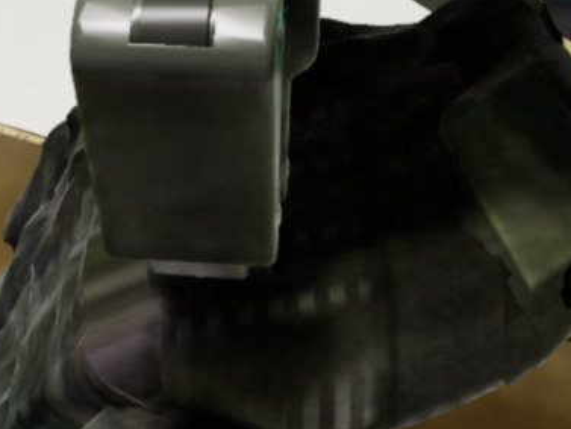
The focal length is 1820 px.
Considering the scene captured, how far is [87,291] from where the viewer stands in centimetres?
33.3

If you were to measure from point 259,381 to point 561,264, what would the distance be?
59mm

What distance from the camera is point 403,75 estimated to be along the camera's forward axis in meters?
0.365

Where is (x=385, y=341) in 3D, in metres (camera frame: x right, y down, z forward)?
(0.017, 0.022, 0.315)

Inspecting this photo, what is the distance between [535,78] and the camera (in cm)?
34.7

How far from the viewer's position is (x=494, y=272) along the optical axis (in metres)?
0.323

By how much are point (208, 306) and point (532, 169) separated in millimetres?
66

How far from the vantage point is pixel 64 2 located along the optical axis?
2.908ft

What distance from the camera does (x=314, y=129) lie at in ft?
1.165

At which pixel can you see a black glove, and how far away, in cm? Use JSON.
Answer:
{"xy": [412, 196], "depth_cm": 33.8}

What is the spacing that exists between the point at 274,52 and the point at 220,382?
9.2 cm

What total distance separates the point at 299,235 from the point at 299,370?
0.031 meters

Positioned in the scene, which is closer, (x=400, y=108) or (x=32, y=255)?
(x=400, y=108)

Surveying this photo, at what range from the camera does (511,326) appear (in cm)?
32.6

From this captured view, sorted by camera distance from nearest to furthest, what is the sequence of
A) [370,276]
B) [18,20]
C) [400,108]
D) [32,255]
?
1. [370,276]
2. [400,108]
3. [32,255]
4. [18,20]

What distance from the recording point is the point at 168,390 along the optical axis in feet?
1.052

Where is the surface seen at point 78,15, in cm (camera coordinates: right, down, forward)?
(-2.8, -2.6, 24.0)

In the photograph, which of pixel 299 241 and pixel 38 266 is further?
pixel 38 266
